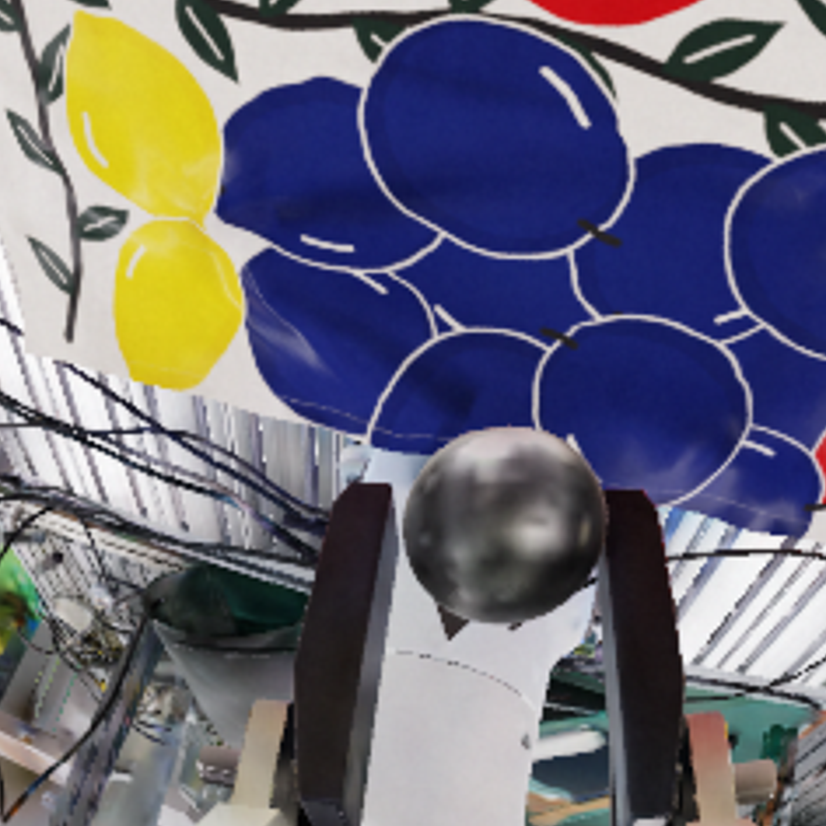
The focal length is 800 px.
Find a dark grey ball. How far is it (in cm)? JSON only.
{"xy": [537, 512], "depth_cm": 11.1}
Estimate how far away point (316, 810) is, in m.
0.084
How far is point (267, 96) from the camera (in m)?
0.337
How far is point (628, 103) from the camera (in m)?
0.313
